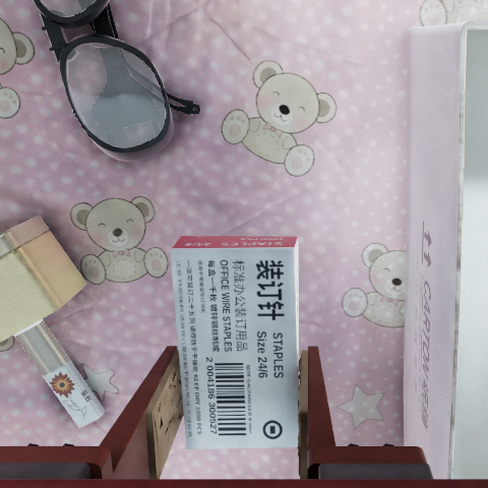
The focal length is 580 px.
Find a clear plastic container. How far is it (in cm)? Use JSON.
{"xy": [48, 357], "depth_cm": 37.4}
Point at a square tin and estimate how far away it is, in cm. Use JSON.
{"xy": [38, 264], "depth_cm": 32.8}
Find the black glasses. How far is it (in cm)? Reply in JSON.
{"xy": [99, 88], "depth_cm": 32.0}
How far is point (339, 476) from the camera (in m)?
0.118
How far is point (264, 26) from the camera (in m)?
0.335
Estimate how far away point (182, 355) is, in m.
0.181
